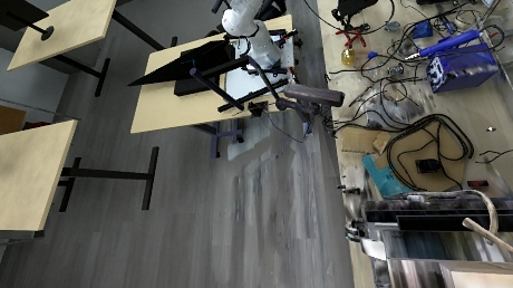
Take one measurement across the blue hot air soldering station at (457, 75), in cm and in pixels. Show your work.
Real size ≈ 14.4 cm
Edge pixels: (454, 53), (460, 89)
Size in pixels = √((460 - 454)² + (89 - 53)²) = 36 px
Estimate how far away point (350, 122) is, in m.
0.900
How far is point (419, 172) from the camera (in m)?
0.735
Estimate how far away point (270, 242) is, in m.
1.658
